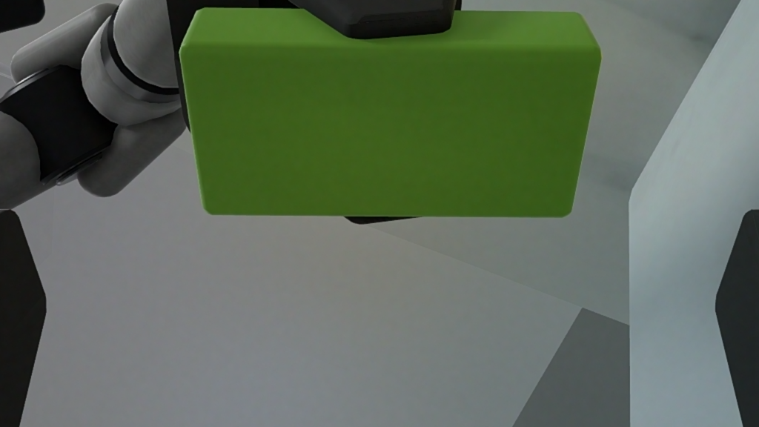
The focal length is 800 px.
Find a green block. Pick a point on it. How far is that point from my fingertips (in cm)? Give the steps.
Where the fingertips would meet: at (381, 255), depth ≈ 8.7 cm
Green block: at (329, 147), depth ≈ 11.7 cm
Ahead = object depth − fingertip depth = 11.7 − 8.7 = 3.0 cm
Right of the fingertips ≈ -0.7 cm
Down from the fingertips ≈ -1.4 cm
Distance = √(ahead² + right² + down²) = √(3.0² + (-0.7)² + (-1.4)²) = 3.4 cm
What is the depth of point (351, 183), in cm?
12.0
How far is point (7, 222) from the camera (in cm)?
8.1
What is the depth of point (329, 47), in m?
0.108
